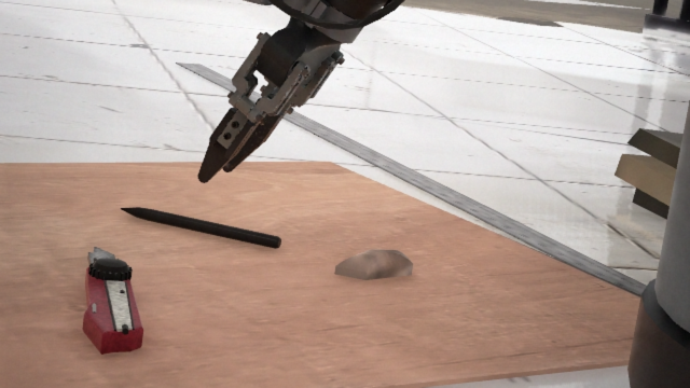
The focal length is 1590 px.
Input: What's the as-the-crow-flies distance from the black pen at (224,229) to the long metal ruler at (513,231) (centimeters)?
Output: 27.7
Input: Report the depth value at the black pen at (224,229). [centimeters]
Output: 113.8
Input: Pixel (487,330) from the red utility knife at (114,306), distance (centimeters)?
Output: 24.5
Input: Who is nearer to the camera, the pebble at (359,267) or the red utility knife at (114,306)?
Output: red utility knife
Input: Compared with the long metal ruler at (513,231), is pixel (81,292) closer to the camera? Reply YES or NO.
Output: YES.
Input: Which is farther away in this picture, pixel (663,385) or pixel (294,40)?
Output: pixel (294,40)
